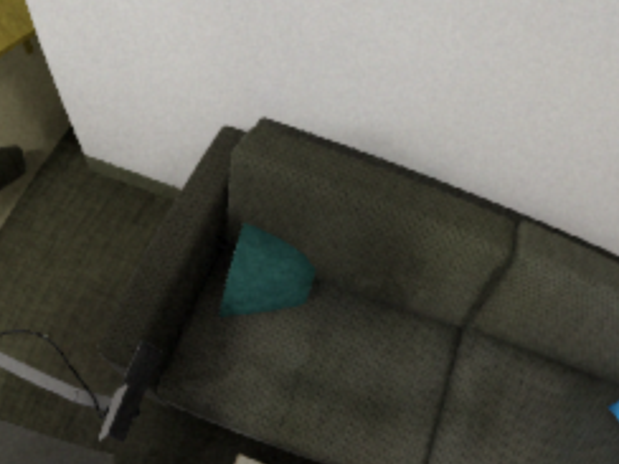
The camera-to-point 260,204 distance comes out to 5 feet.
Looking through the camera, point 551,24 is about 3 feet away.
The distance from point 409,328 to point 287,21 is 3 feet.
